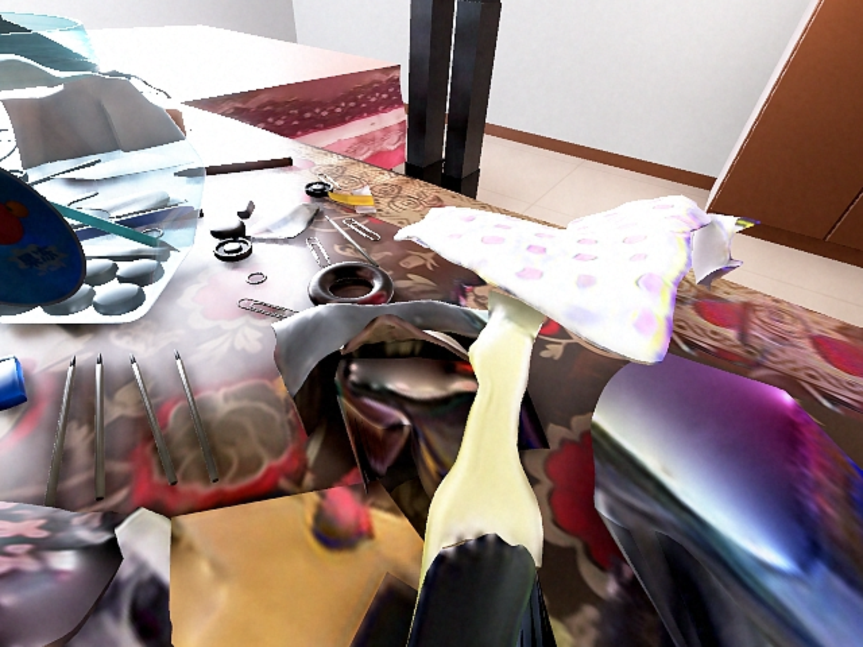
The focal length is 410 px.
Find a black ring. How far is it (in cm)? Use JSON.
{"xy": [380, 278], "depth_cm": 27.7}
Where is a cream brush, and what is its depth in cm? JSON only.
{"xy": [484, 585], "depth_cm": 11.2}
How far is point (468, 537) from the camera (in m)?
0.127
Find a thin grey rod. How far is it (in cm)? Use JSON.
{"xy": [97, 437], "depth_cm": 18.1}
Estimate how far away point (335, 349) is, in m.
0.187
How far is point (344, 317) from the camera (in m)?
0.207
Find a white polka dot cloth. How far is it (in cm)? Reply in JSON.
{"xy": [631, 303], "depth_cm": 15.2}
